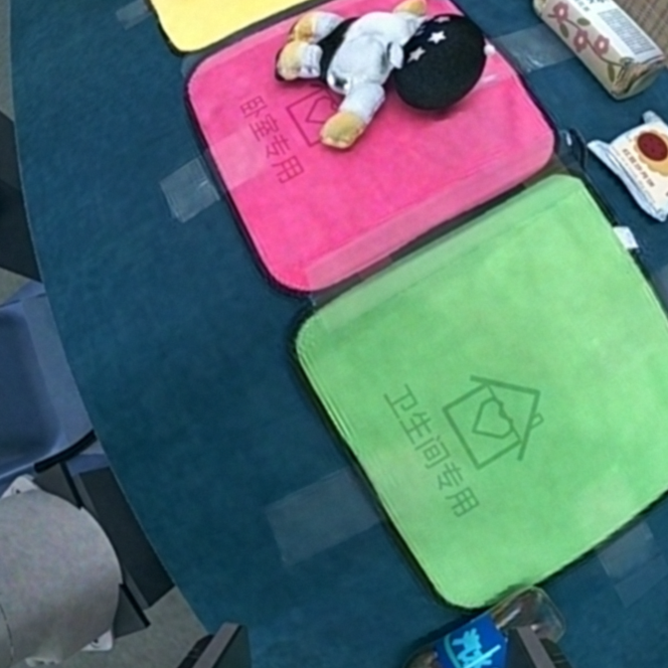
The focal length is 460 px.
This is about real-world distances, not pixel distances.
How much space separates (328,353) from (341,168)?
15.8 cm

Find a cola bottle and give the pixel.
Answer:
[483,645]

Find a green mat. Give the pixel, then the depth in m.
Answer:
(534,317), 0.345 m

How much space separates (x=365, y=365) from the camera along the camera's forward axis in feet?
1.168

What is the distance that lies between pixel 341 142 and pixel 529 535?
35.6cm

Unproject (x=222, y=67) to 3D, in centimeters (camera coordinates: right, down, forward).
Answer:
(-12.1, -26.9, 41.1)

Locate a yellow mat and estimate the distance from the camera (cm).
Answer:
(249, 5), 42.1 cm

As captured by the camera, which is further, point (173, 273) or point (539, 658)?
point (173, 273)

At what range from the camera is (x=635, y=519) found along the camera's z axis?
0.311m

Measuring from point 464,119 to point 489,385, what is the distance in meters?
0.235

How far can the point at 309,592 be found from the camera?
1.118 ft

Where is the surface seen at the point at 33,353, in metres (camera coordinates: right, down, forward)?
(-0.431, 0.030, 0.569)

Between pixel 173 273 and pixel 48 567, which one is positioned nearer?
pixel 48 567

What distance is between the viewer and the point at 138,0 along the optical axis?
0.451m

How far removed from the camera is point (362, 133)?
15.04 inches

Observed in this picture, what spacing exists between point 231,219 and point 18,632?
0.374m

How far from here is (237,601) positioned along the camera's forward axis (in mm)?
347

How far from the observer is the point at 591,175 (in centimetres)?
35.6

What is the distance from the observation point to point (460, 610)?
321 mm

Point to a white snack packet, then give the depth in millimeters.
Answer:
(663, 179), 328 millimeters

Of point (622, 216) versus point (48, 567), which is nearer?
point (48, 567)
